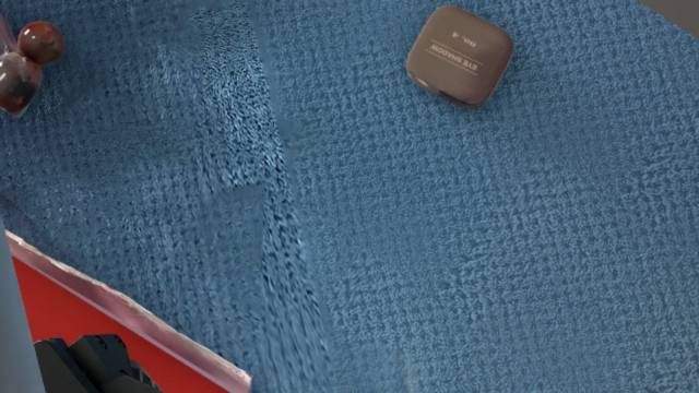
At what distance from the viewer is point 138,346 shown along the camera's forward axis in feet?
1.718

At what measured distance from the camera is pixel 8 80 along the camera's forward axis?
53.0 centimetres

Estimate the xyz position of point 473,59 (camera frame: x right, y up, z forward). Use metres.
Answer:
(0.071, 0.078, 0.512)

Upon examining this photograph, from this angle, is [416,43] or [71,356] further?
[416,43]

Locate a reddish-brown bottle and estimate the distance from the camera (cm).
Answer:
(13, 95), 53.3 cm

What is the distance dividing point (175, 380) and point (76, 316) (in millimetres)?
71

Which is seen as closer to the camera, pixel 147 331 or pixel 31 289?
pixel 147 331

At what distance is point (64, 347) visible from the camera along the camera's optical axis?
295 mm

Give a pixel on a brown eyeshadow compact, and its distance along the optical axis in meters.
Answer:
(473,61), 0.512 meters

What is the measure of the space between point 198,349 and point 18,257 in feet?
0.462

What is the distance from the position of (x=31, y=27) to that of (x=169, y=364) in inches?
8.53

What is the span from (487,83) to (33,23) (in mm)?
273

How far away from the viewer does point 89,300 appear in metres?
0.535

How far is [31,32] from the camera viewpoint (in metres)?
0.534

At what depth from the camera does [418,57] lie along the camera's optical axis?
516 mm

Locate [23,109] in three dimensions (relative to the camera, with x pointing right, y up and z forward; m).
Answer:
(-0.198, 0.053, 0.544)

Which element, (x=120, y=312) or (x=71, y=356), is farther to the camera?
(x=120, y=312)

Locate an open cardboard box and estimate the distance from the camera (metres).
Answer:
(211, 365), 0.490 metres

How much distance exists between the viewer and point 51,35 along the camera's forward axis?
538mm

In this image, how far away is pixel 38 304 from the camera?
534 mm
